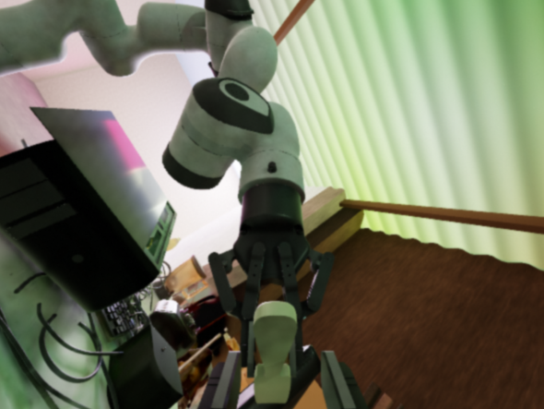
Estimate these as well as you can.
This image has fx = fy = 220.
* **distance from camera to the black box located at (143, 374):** 48.4 cm
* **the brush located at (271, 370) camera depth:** 15.8 cm
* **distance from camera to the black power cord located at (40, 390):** 33.7 cm
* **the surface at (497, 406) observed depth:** 99.7 cm
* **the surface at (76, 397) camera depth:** 40.0 cm
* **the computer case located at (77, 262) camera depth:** 46.1 cm
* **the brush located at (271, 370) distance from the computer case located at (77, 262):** 49.5 cm
